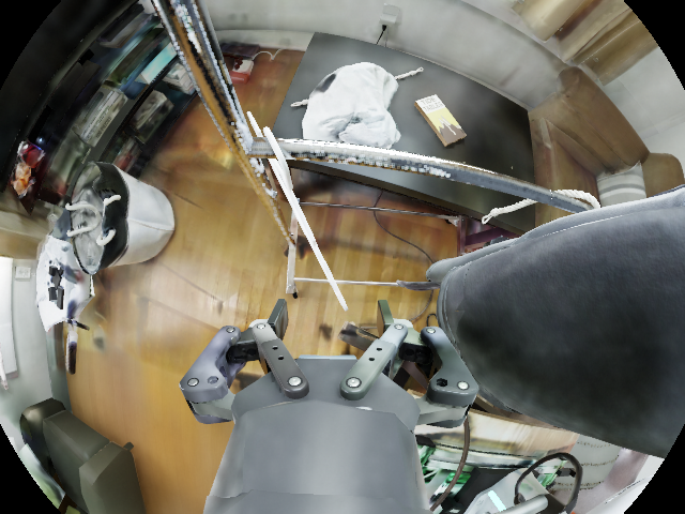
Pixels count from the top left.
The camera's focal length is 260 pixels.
**is the white clothes hanger at (286,175) nearer to camera compared to the clothes rack at (191,42)**
No

**What's the as-the-crow-flies distance from the clothes rack at (191,42) to the white clothes hanger at (286,175)?**
16.5 cm or so.

**Find the depth of pixel (87,136).**
It's roughly 66.3 cm from the lens.

**camera to the book at (441,124) distance pls**
Approximately 69.7 cm.

**What's the distance from my viewpoint to the basket at (126,231)?**
71.2 cm, roughly.

**How far back from the lens is pixel (167,346)?**
It's roughly 98.6 cm from the lens.

**Figure out whether pixel (191,23) or pixel (109,339) is nearer the camera.**
Going with pixel (191,23).

